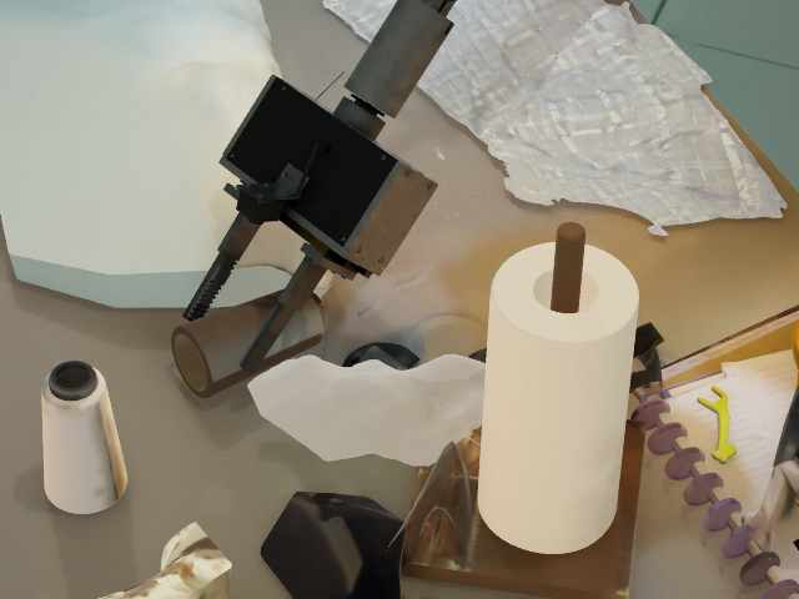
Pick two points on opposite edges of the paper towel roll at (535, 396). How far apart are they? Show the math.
Physical span ≈ 9.2 cm
Edge pixels: (484, 393), (627, 403)
Span in the image = √((627 - 484)² + (403 - 393)²) = 143 px
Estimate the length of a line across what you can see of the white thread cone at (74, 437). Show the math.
Physical span ≈ 5.1 cm
Edge pixels: (42, 438), (118, 436)
Span in the image = √((118 - 42)² + (438 - 436)²) = 76 px
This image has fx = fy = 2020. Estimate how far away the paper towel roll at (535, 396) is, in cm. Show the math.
Depth = focal length · physical span / span in the image = 2020 · 9.2 / 143 = 130.0 cm
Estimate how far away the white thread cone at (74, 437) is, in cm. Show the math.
Depth = focal length · physical span / span in the image = 2020 · 5.1 / 76 = 135.6 cm
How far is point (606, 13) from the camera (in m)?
1.82
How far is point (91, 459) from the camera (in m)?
1.36
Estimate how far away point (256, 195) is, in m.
1.41
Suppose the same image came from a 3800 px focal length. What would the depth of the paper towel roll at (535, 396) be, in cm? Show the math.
Depth = focal length · physical span / span in the image = 3800 · 9.2 / 143 = 244.5 cm
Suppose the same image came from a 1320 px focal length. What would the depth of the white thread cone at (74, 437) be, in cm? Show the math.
Depth = focal length · physical span / span in the image = 1320 · 5.1 / 76 = 88.6 cm
